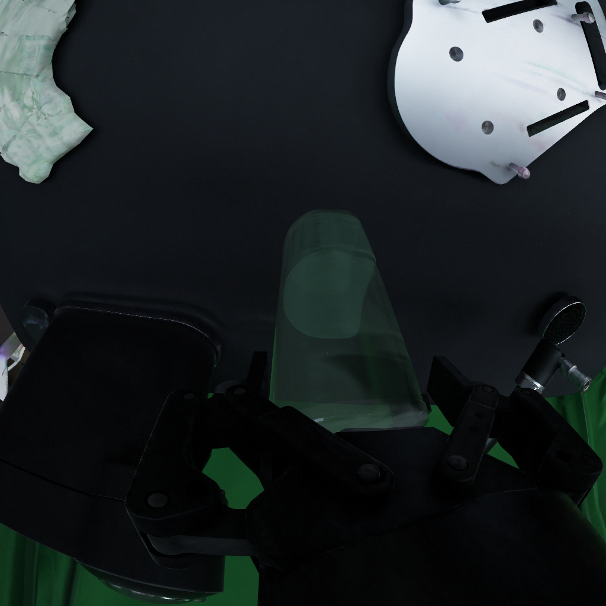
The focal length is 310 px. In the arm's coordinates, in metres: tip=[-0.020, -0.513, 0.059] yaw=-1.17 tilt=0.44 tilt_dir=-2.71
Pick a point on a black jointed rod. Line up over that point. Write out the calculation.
Black jointed rod: pixel (541, 358)
Spot straight below the gripper: (332, 268)
Gap right in the picture ≈ 0.197 m
Gap up in the picture ≈ -0.040 m
Picture right, in the arm's axes = (cos(yaw), sin(yaw)) = (cos(-1.17), sin(-1.17)) = (0.390, -0.921)
Picture up, in the arm's axes = (-sin(yaw), cos(yaw)) = (0.921, 0.390)
Move = gap right * picture right + gap up * picture up = 0.197 * (0.390, -0.921) + (-0.040) * (0.921, 0.390) = (0.040, -0.197) m
New position = tip + move = (-0.020, -0.513) + (0.040, -0.197) = (0.020, -0.710) m
Length of the move = sqrt(0.040^2 + (-0.197)^2) = 0.201 m
Lined up already (within 0.02 m)? 0.201 >= 0.02, so no
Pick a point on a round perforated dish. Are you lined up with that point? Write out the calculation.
Round perforated dish: pixel (543, 324)
Spot straight below the gripper: (332, 268)
Gap right in the picture ≈ 0.330 m
Gap up in the picture ≈ -0.102 m
Picture right, in the arm's axes = (cos(yaw), sin(yaw)) = (cos(-1.17), sin(-1.17)) = (0.390, -0.921)
Picture up, in the arm's axes = (-sin(yaw), cos(yaw)) = (0.921, 0.390)
Move = gap right * picture right + gap up * picture up = 0.330 * (0.390, -0.921) + (-0.102) * (0.921, 0.390) = (0.035, -0.344) m
New position = tip + move = (-0.020, -0.513) + (0.035, -0.344) = (0.015, -0.857) m
Length of the move = sqrt(0.035^2 + (-0.344)^2) = 0.346 m
Lined up (within 0.02 m)? 0.346 >= 0.02, so no
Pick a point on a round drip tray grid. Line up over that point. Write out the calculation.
Round drip tray grid: pixel (560, 330)
Spot straight below the gripper: (332, 268)
Gap right in the picture ≈ 0.375 m
Gap up in the picture ≈ -0.111 m
Picture right, in the arm's axes = (cos(yaw), sin(yaw)) = (cos(-1.17), sin(-1.17)) = (0.390, -0.921)
Picture up, in the arm's axes = (-sin(yaw), cos(yaw)) = (0.921, 0.390)
Move = gap right * picture right + gap up * picture up = 0.375 * (0.390, -0.921) + (-0.111) * (0.921, 0.390) = (0.044, -0.389) m
New position = tip + move = (-0.020, -0.513) + (0.044, -0.389) = (0.024, -0.902) m
Length of the move = sqrt(0.044^2 + (-0.389)^2) = 0.391 m
Lined up already (within 0.02 m)? 0.391 >= 0.02, so no
